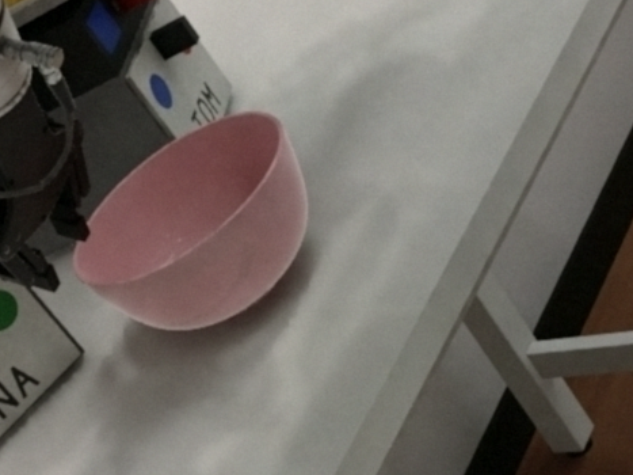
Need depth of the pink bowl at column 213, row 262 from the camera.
about 92.1 cm

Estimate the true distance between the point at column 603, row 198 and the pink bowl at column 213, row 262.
about 130.3 cm

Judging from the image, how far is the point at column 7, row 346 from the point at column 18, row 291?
about 3.5 cm

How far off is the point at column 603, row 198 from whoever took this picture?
about 215.4 cm

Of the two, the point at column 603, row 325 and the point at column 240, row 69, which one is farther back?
the point at column 603, row 325

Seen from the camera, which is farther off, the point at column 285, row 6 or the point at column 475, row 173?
the point at column 285, row 6

